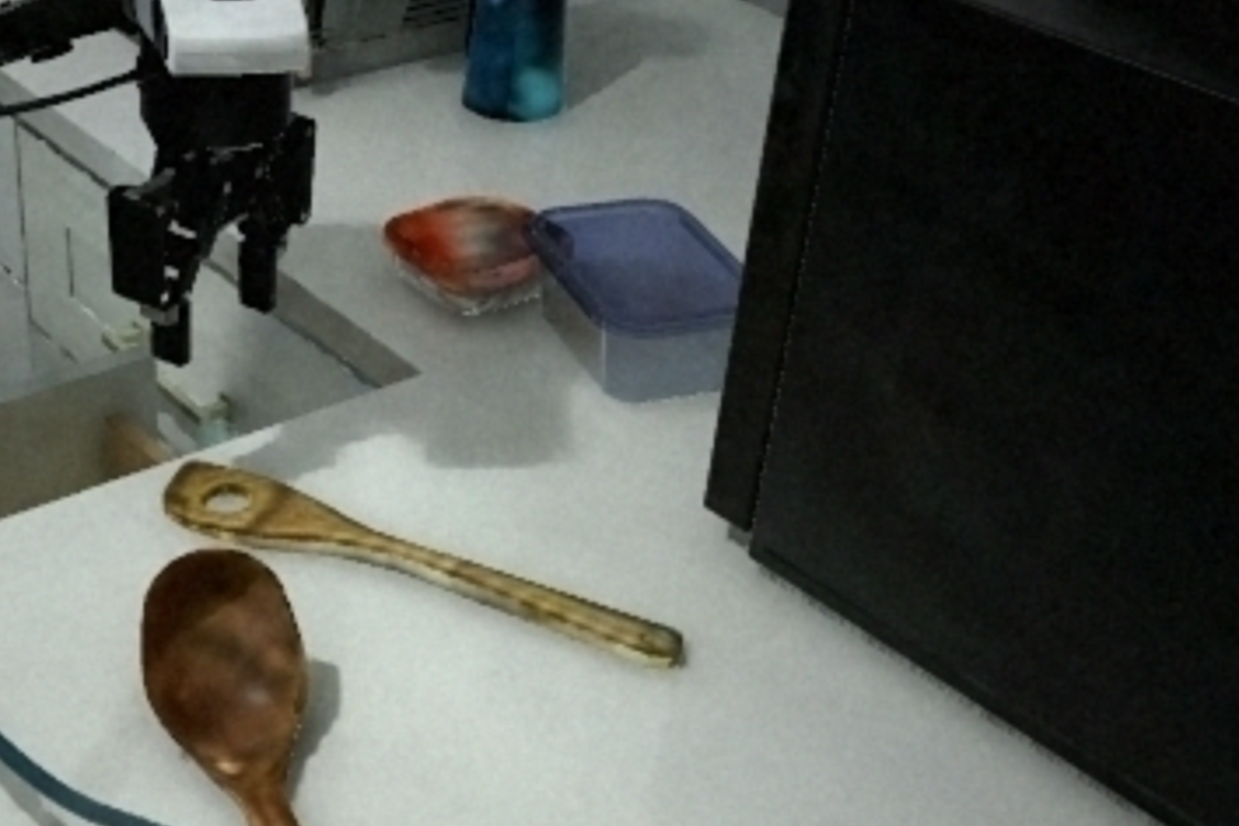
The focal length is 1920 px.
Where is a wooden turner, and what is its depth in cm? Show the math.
Position in the image: (334, 533)
Edges: (168, 486), (682, 639)
Size in the image = √((682 - 168)² + (639 - 486)²) = 536 px
Physical size ≈ 29.2 cm
Distance from the camera = focal length · physical size / size in the image = 1920 · 29.2 / 536 = 104.6 cm
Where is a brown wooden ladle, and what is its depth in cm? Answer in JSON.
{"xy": [236, 733], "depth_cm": 88.8}
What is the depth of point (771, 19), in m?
1.688
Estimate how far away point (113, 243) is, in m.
0.940
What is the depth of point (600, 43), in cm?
162.4
